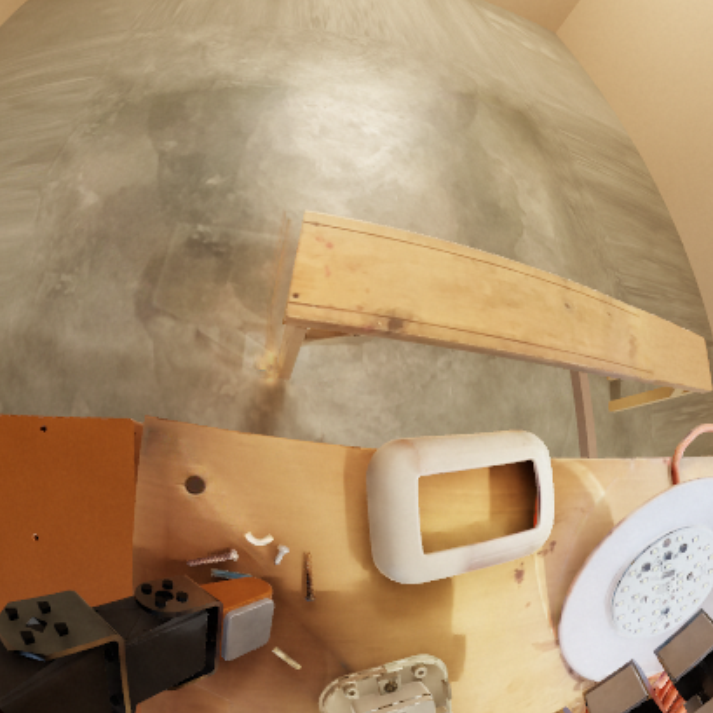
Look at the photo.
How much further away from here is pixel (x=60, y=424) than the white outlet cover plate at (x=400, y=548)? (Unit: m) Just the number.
0.324
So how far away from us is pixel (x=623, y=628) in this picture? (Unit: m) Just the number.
0.157
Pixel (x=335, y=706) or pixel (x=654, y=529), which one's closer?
pixel (x=335, y=706)
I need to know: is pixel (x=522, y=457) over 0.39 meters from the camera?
No.
